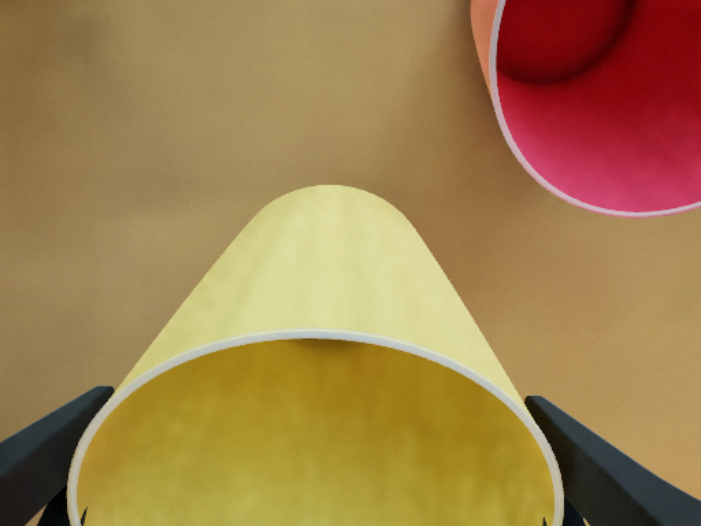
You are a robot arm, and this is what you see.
What's the distance to the spot at pixel x=75, y=356 from the camera position, in cm? Just the number. -> 26
If I'm looking through this camera, how far away is the spot at pixel x=126, y=499, in cm? Just the number. -> 11
Distance of the spot at pixel x=154, y=77 from camera < 9.6 centimetres? -> no
